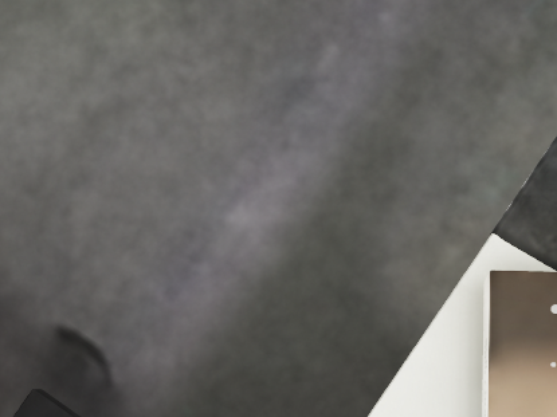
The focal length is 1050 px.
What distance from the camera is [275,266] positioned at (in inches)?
40.97

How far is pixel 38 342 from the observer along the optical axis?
1055 millimetres

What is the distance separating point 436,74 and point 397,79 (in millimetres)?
40

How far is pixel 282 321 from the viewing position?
102.9cm

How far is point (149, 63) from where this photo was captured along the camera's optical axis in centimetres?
109.8

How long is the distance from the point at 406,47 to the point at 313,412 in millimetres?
380

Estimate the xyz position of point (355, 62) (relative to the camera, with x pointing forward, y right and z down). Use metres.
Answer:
(1.072, 0.078, -0.149)

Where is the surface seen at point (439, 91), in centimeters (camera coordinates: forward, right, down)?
(105.5, 16.3, -11.8)

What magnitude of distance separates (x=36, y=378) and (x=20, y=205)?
17.6cm

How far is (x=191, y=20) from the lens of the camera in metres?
1.10

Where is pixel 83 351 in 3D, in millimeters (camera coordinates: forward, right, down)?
(1048, -191, 142)

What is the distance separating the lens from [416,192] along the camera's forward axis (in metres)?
1.04

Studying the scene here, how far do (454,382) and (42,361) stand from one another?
86.6 cm

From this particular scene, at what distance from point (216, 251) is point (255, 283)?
0.05 m

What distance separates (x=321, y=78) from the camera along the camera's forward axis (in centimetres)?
107.3

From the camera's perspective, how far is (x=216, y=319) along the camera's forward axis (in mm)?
1038

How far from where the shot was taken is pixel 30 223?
1080mm
